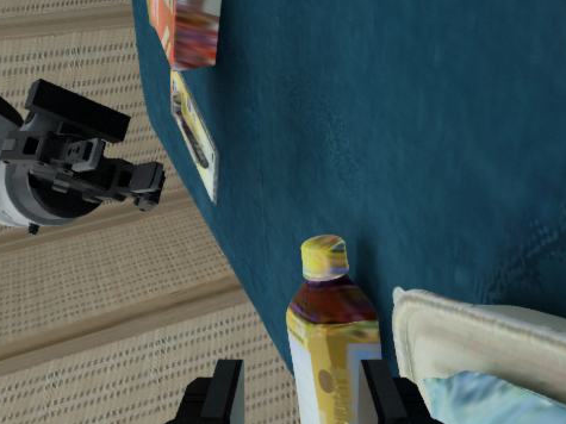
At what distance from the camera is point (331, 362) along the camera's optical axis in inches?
20.82

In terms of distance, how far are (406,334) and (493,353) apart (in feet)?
0.27

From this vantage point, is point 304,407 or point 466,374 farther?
point 304,407

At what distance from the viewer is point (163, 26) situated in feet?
2.57

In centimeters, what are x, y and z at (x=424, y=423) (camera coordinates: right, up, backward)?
(3.0, -4.4, -15.1)

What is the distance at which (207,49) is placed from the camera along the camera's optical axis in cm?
78.4

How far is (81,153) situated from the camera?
0.53 meters

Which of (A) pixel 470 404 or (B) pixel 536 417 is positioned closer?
(B) pixel 536 417

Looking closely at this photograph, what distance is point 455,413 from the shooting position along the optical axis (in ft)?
0.98

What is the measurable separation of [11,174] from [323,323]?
326 mm

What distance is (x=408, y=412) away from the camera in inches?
6.70

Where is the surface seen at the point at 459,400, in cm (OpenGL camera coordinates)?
(7.3, -7.8, -30.0)

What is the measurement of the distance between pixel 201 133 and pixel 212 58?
0.14 m

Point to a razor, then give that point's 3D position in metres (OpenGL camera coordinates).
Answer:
[180,106], at (-0.137, 0.141, -0.976)

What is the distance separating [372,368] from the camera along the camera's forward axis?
186 millimetres

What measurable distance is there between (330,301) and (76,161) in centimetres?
21.3

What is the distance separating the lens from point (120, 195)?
0.60 m

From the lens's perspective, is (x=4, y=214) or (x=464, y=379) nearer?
(x=464, y=379)
